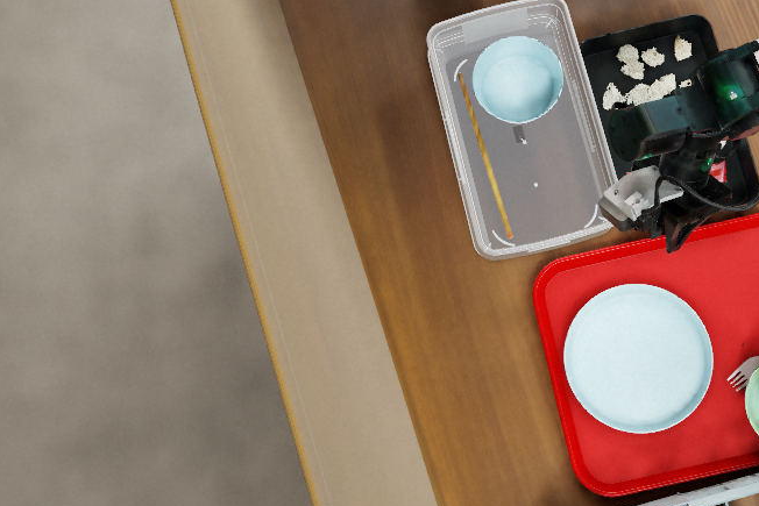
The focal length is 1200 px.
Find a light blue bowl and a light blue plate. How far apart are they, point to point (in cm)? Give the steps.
Light blue bowl: at (522, 85), depth ≈ 161.3 cm
Light blue plate: at (654, 360), depth ≈ 151.1 cm
Difference across the image ≈ 38.8 cm
Depth difference = 161.3 - 151.1 = 10.2 cm
Distance = √(difference across the image² + depth difference²) = √(38.8² + 10.2²) = 40.1 cm
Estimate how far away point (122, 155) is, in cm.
245.2
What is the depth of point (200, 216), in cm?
240.6
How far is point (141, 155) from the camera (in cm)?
244.9
